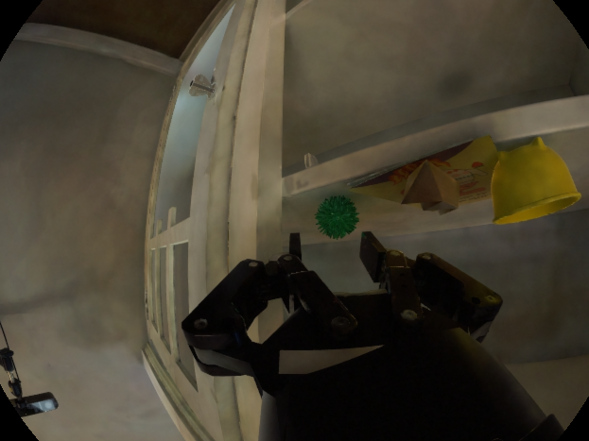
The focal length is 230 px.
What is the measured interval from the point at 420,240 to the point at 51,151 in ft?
3.27

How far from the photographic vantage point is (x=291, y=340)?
7.2 centimetres

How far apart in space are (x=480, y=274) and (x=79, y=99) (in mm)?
1150

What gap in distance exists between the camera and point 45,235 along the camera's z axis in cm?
36.1

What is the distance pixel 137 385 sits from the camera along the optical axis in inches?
17.97

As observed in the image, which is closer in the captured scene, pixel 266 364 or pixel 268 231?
pixel 266 364

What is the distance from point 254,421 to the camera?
16.0 cm

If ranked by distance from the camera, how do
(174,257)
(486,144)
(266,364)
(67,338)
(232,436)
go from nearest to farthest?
1. (266,364)
2. (486,144)
3. (232,436)
4. (174,257)
5. (67,338)

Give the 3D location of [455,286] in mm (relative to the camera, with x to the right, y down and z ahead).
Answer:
(80, 33, 93)

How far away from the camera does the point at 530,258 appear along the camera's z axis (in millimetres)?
283

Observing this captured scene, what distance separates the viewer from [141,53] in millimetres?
560

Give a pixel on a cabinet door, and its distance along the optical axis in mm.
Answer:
(198,260), 209 mm

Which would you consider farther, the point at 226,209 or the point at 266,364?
the point at 226,209

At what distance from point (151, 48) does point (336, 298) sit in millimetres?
978

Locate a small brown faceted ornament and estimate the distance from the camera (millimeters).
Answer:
[426, 184], 116 millimeters

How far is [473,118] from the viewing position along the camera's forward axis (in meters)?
0.10

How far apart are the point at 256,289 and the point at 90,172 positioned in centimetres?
68.1

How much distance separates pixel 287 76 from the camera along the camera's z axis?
1.264 feet

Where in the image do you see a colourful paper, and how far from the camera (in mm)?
[476,180], 137 mm

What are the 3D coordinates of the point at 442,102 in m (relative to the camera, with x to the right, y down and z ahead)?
(0.339, -0.272, 0.412)

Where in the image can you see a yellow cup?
(530,181)

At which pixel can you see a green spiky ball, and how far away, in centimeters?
(337,217), 18.7 centimeters
